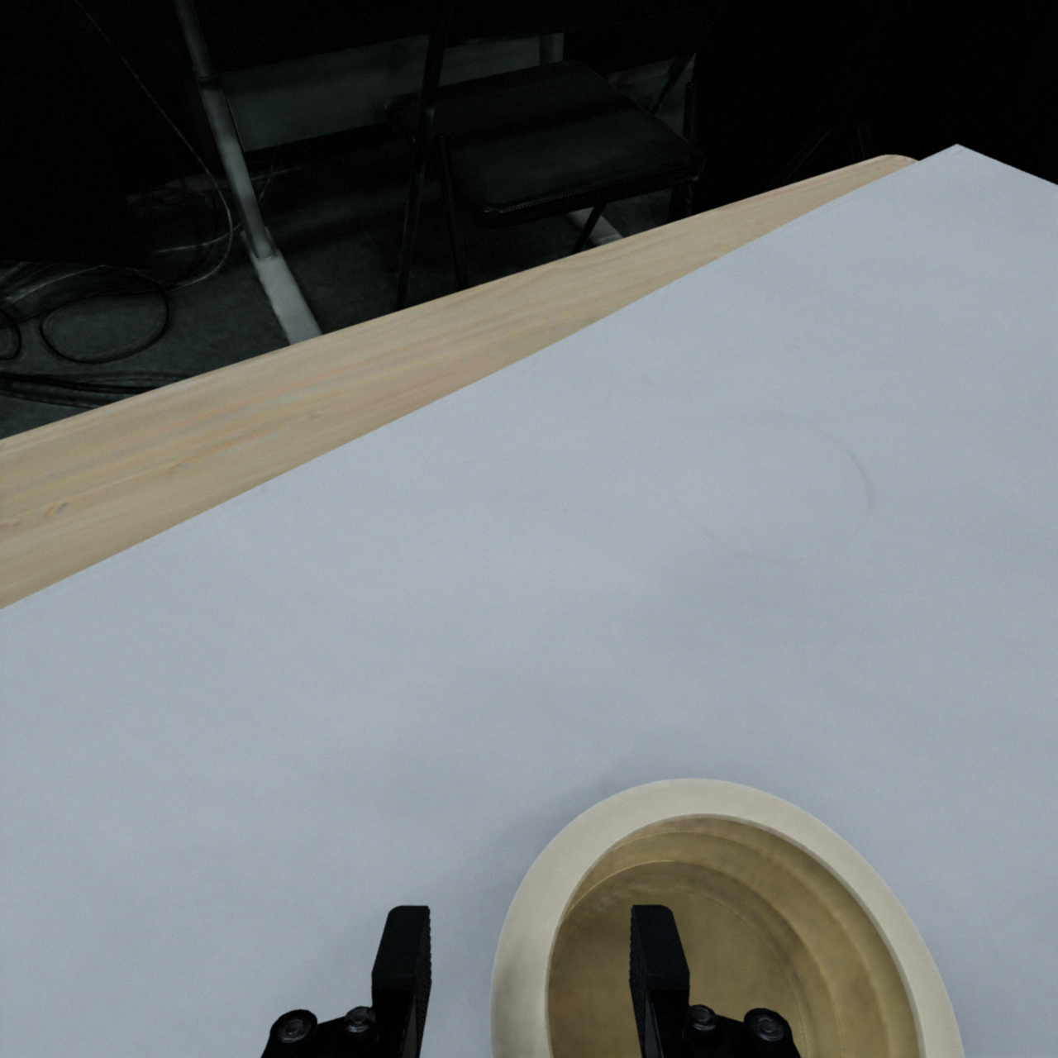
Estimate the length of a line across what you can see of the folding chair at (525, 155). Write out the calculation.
Real span ~ 44.3 cm
Opposite edges: (413, 155), (705, 155)
Span in pixels = 705 - 413 = 292 px
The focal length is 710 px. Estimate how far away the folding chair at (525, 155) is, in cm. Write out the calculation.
Distance from the camera = focal length * real span / span in pixels = 710 * 44.3 / 292 = 107.7 cm
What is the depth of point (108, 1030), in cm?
23.3
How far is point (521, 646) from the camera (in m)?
0.313
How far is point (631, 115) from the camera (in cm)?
116.8
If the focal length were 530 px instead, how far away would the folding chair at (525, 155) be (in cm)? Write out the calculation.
Distance from the camera = focal length * real span / span in pixels = 530 * 44.3 / 292 = 80.4 cm
